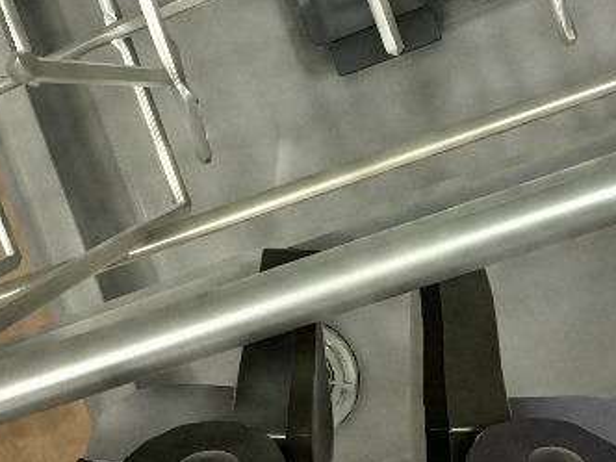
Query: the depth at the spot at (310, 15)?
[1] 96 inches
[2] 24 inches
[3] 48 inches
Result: 2
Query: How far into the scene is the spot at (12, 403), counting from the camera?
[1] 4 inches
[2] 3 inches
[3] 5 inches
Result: 1
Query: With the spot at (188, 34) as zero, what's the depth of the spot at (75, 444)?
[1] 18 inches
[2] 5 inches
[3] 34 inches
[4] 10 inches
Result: 4
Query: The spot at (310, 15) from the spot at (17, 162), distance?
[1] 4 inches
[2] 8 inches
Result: 2
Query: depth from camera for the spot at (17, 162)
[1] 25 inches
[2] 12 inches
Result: 1
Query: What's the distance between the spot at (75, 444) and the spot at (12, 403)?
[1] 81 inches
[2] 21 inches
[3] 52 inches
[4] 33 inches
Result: 4
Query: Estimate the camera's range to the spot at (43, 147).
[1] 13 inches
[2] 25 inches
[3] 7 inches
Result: 2
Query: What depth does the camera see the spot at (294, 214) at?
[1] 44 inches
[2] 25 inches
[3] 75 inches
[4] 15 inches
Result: 2
